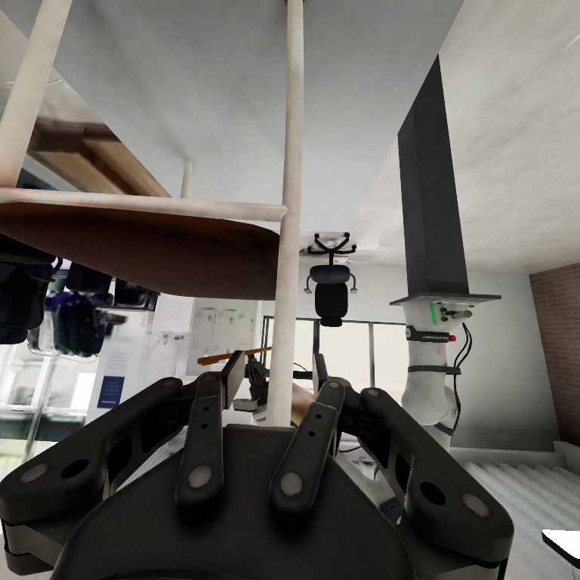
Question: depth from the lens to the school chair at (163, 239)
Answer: 8.3 inches

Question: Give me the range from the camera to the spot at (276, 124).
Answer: 20.2 inches

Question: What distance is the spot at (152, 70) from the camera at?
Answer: 16.4 inches

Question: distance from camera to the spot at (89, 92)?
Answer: 18.2 inches

